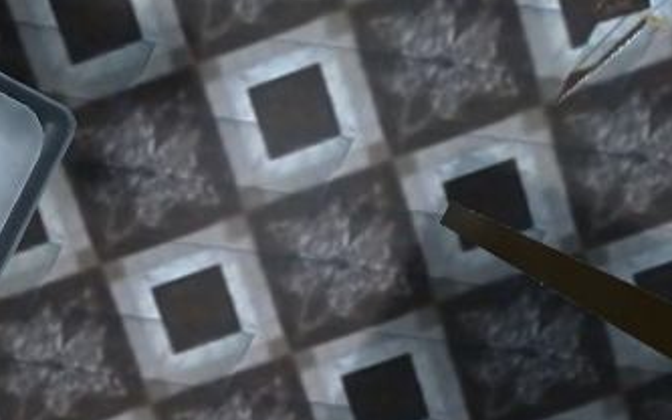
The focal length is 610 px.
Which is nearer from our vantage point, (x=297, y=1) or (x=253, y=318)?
(x=297, y=1)

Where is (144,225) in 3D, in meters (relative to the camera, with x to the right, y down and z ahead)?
(-0.243, 0.020, 0.741)

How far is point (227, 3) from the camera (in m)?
0.710

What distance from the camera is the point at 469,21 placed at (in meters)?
0.769

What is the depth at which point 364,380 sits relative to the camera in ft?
2.728

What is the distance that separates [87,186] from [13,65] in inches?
6.92

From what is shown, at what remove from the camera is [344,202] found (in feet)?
2.568

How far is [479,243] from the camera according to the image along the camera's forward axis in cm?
69.5

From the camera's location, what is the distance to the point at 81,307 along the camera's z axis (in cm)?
74.6

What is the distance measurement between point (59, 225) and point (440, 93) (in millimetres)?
506

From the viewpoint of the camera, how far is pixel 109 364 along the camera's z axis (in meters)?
0.766

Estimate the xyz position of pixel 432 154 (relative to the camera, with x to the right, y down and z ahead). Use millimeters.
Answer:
(116, -71, 792)

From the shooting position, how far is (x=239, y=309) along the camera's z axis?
78.4cm

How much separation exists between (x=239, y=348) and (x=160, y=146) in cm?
28.1

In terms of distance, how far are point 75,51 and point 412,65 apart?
41.6cm

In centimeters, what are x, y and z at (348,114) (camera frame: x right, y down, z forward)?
(1.2, -12.0, 76.3)

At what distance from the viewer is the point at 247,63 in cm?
72.8

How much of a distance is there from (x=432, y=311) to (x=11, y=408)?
565 millimetres

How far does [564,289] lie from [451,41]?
0.358 meters
